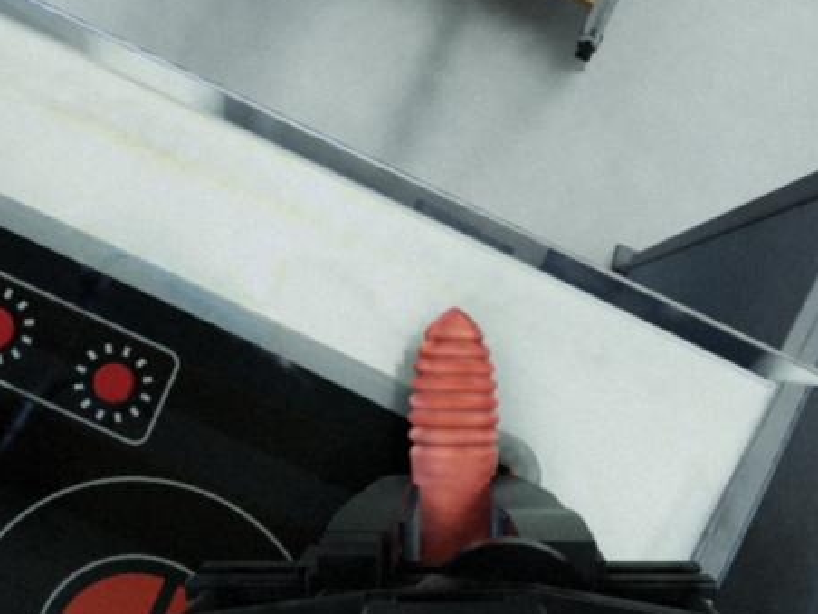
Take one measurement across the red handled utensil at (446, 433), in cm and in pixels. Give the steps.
Real size: about 2.3 cm
Edges: (409, 433), (499, 433)
Apparent size = 499 - 409 = 90 px
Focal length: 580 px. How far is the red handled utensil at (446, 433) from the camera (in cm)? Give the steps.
Distance from the camera = focal length * real size / apparent size = 580 * 2.3 / 90 = 14.8 cm
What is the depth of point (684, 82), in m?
0.683
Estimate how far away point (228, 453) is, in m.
0.167
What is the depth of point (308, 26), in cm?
68.0
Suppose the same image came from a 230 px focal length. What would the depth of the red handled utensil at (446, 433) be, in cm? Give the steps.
Distance from the camera = focal length * real size / apparent size = 230 * 2.3 / 90 = 5.9 cm
